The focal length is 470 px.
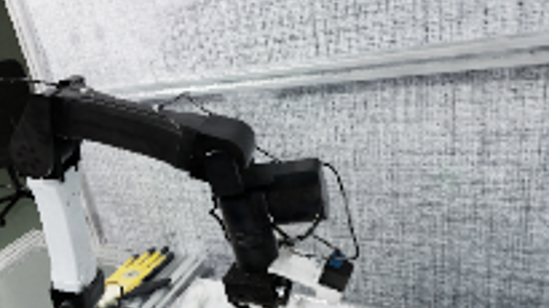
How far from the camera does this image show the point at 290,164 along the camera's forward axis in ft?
1.842

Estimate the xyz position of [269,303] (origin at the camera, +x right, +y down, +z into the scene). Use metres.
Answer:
(-0.012, 0.183, 0.569)

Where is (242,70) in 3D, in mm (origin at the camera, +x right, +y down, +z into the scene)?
(-61, -129, 762)

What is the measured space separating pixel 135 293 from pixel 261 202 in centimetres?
45.2

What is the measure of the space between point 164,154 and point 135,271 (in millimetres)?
496

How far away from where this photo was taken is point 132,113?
53.1 cm

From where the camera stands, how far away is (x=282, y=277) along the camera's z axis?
59.5 centimetres

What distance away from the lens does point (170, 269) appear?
3.163 ft

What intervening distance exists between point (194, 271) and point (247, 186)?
1.573 ft

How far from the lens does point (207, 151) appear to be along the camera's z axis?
1.720 ft

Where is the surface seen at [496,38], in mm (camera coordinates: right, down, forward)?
(240, -128, 643)

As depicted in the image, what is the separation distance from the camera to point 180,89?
2.678 feet

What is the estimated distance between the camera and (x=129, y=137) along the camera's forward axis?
53.8cm

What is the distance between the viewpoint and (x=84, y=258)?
0.644 meters

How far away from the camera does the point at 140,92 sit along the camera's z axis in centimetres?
85.2
